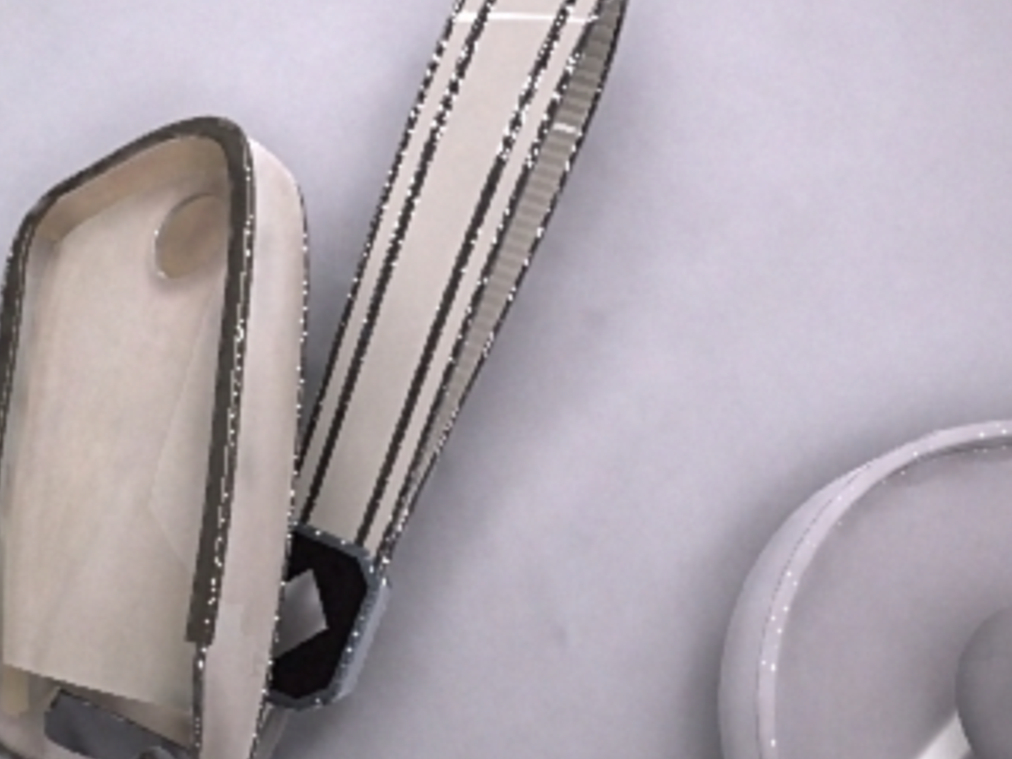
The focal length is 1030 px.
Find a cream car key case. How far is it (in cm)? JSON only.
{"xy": [197, 479], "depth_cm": 9.6}
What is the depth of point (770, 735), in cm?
9.4
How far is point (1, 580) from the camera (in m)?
0.11
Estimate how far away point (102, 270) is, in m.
0.12
